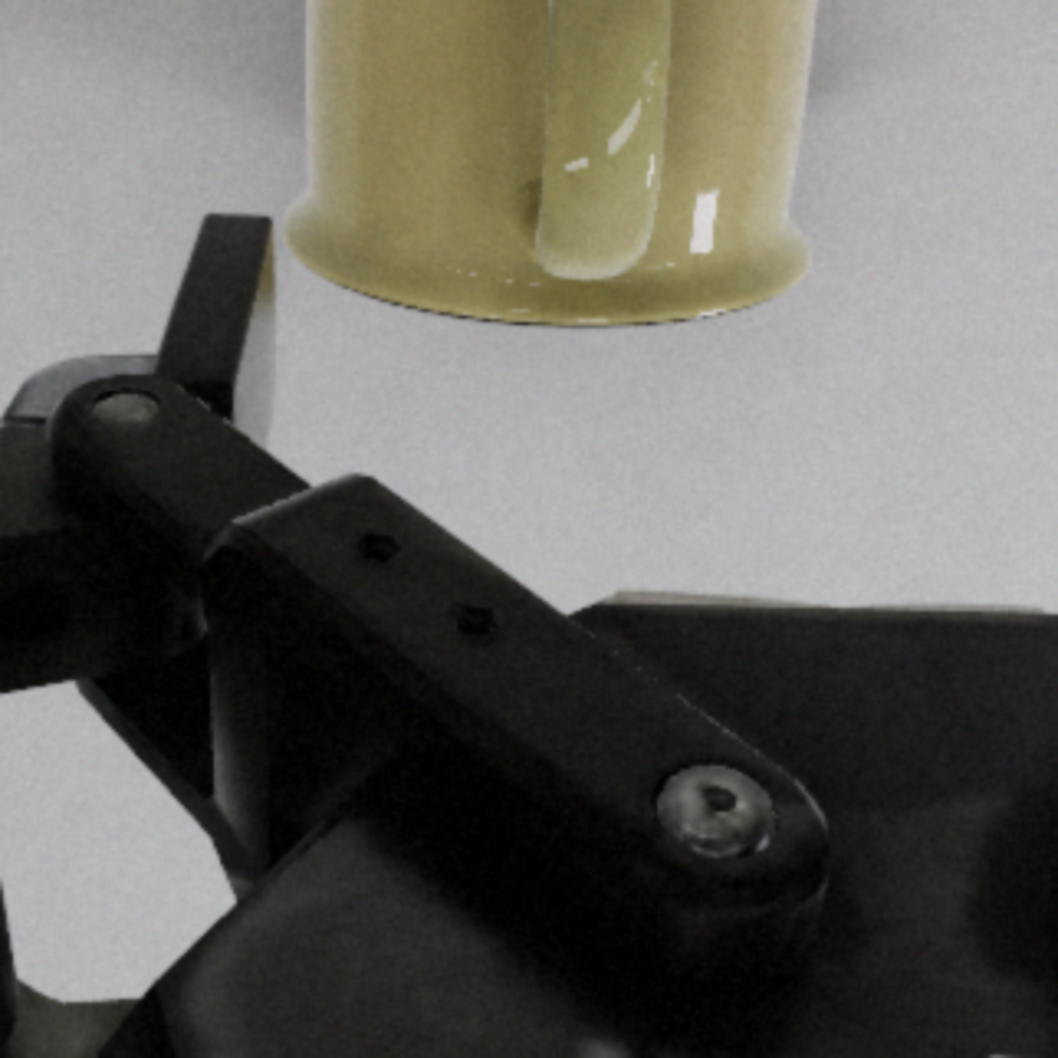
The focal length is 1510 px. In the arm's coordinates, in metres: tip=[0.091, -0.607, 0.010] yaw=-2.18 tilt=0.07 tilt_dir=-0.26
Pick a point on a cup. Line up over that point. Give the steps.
Cup: at (609, 37)
Spot straight below the gripper: (639, 180)
Error right in the picture: about -0.005 m
Error up in the picture: about 0.018 m
Picture right, in the arm's axes = (cos(yaw), sin(yaw)) = (cos(-2.18), sin(-2.18)) = (-0.572, -0.820)
Picture up, in the arm's axes = (-sin(yaw), cos(yaw)) = (0.820, -0.572)
Move = error right * picture right + error up * picture up = -0.005 * (-0.572, -0.820) + 0.018 * (0.820, -0.572) = (0.018, -0.006) m
Target = tip + move = (0.091, -0.607) + (0.018, -0.006) = (0.109, -0.613) m
Distance to move = sqrt(0.018^2 + (-0.006)^2) = 0.019 m
Lined up before the move (within 0.02 m)? 0.019 < 0.02, so yes
